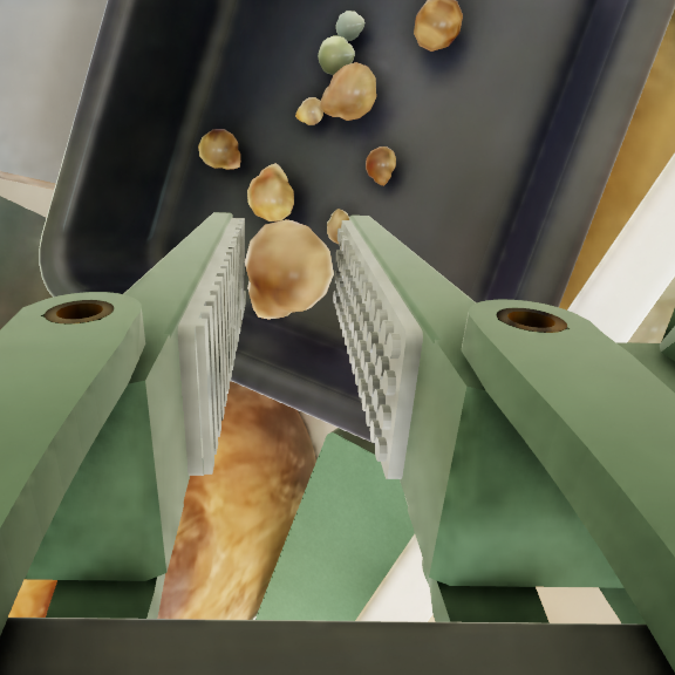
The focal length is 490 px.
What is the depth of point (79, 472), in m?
0.046
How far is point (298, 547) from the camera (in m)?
0.844
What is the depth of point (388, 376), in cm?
6.1
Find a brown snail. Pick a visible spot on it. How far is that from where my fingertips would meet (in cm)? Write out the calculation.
Where the fingertips would meet: pixel (290, 264), depth ~ 11.9 cm
Brown snail: pixel (434, 29), depth ~ 21.9 cm
Ahead = object depth - fingertip depth = 21.9 - 11.9 = 10.0 cm
Right of the fingertips ~ 6.6 cm
Down from the fingertips ~ -12.0 cm
Distance = sqrt(ahead**2 + right**2 + down**2) = sqrt(10.0**2 + 6.6**2 + (-12.0)**2) = 17.0 cm
